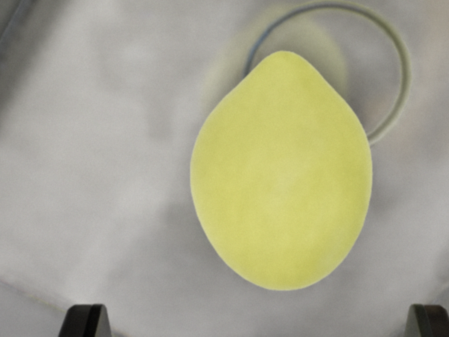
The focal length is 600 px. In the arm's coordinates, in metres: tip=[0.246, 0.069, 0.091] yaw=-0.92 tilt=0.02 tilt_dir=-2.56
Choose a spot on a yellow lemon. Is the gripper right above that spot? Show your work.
Yellow lemon: pixel (252, 192)
Spot straight below the gripper: (256, 284)
Gap right in the image ≈ 0.000 m
Gap up in the image ≈ 0.026 m
Image right, in the arm's axes = (cos(yaw), sin(yaw)) = (cos(-0.92), sin(-0.92)) = (0.606, -0.796)
Image up, in the arm's axes = (-sin(yaw), cos(yaw)) = (0.796, 0.606)
Move = gap right · image right + gap up · image up = 0.000 · (0.606, -0.796) + 0.026 · (0.796, 0.606) = (0.021, 0.016) m
Target = tip + move = (0.246, 0.069) + (0.021, 0.016) = (0.267, 0.085) m
Distance to move = √(0.021² + 0.016²) = 0.026 m
Lined up (within 0.02 m)? 0.026 ≥ 0.02, so no
